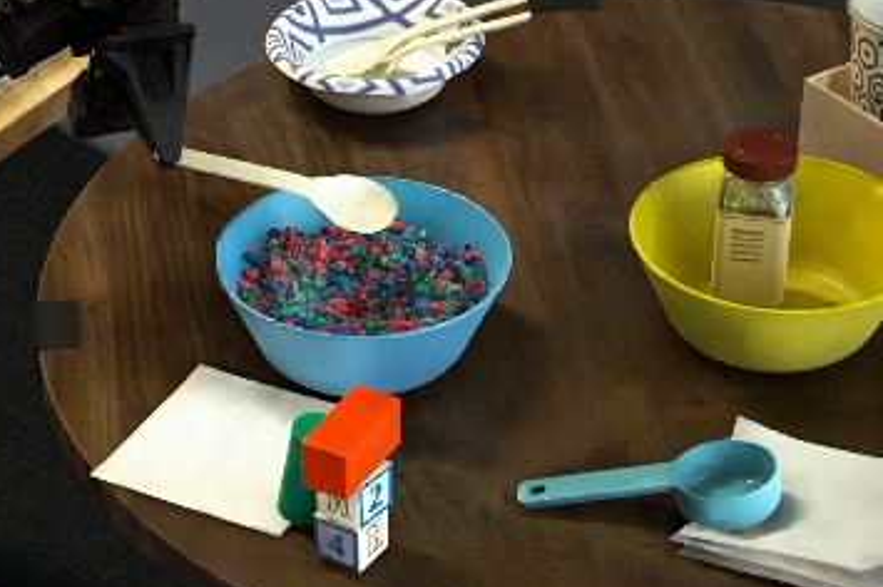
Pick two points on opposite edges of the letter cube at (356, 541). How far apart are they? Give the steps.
True span: about 3.9 cm
Opposite edges: (316, 543), (387, 540)
Apparent span = sqrt((387 - 316)^2 + (543 - 540)^2) = 71 px
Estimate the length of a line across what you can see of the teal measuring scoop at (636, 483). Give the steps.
True span: about 14.5 cm
Opposite edges: (519, 483), (781, 483)
Apparent span = 781 - 519 = 262 px
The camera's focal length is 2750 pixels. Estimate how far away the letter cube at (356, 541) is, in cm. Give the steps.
Distance from the camera = focal length * true span / apparent span = 2750 * 3.9 / 71 = 151.1 cm
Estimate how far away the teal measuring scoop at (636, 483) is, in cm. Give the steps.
Distance from the camera = focal length * true span / apparent span = 2750 * 14.5 / 262 = 152.2 cm
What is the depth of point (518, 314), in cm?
168.6
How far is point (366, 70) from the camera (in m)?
1.913
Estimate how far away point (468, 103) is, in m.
1.895
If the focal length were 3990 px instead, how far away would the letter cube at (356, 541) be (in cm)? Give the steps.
Distance from the camera = focal length * true span / apparent span = 3990 * 3.9 / 71 = 219.2 cm
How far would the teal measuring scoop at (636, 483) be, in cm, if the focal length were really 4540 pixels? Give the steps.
Distance from the camera = focal length * true span / apparent span = 4540 * 14.5 / 262 = 251.3 cm
